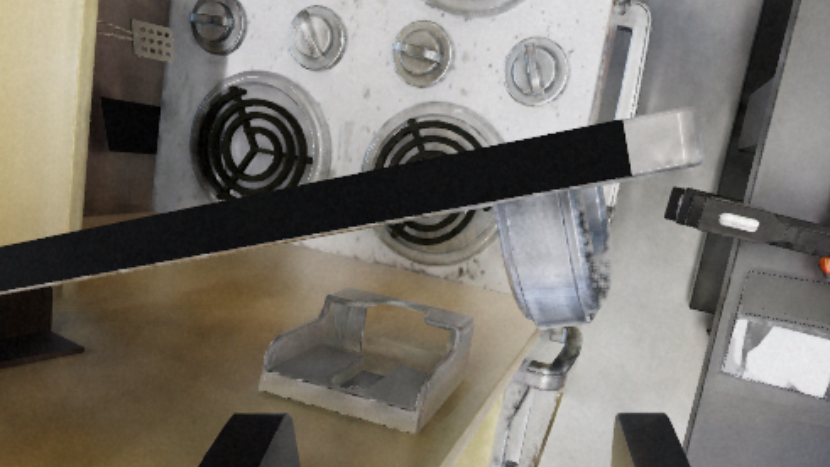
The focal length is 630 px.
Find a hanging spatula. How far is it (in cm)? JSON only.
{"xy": [134, 29], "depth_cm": 46.0}
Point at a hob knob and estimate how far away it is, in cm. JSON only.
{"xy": [320, 41], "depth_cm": 52.4}
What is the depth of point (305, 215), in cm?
10.9
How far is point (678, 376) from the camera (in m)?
1.055
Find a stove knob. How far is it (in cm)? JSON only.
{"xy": [528, 75], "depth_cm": 48.9}
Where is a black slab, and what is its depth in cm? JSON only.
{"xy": [543, 186], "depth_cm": 9.9}
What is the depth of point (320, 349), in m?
0.292
